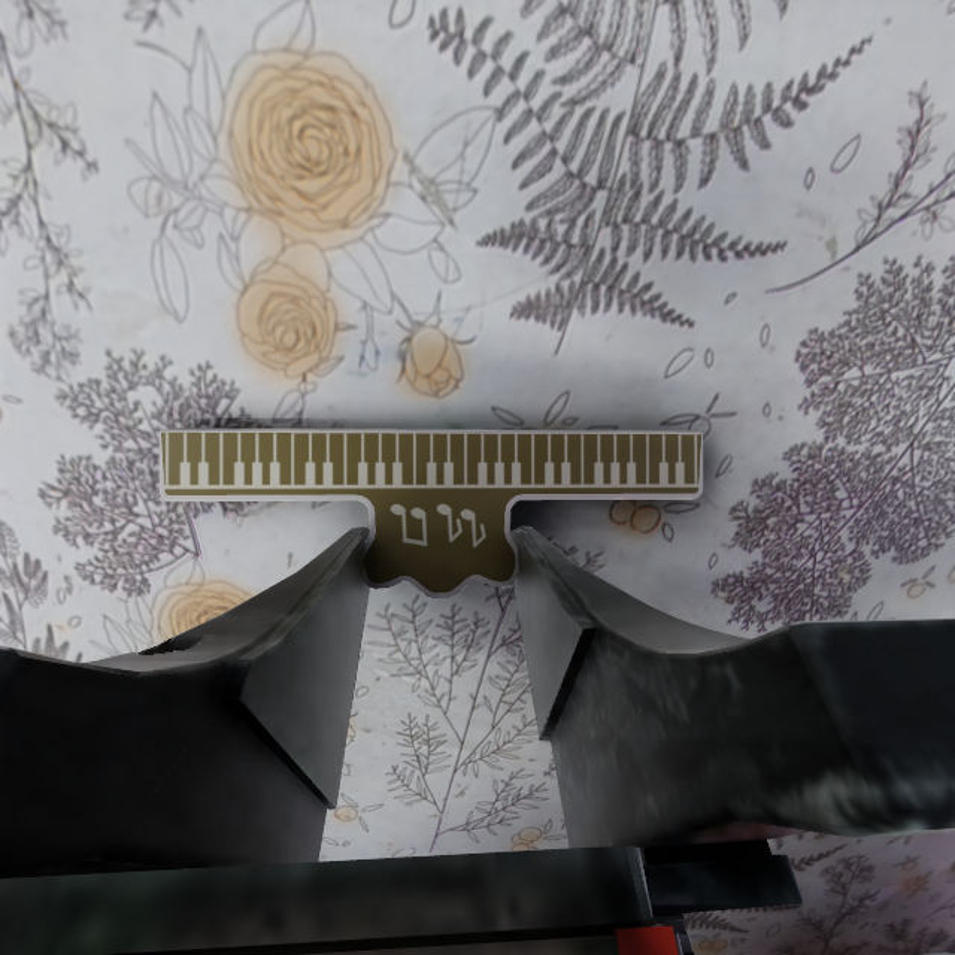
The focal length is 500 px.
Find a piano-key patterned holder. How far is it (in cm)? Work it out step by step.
Position in the image: (427, 518)
Edge pixels: (430, 596), (431, 430)
Apparent size = √((431 - 430)² + (596 - 430)²) = 166 px
True size ≈ 4.6 cm
Distance = focal length · true size / apparent size = 500 · 4.6 / 166 = 13.9 cm
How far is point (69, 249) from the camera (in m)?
0.126
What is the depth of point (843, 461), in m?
0.151
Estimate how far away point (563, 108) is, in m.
0.117
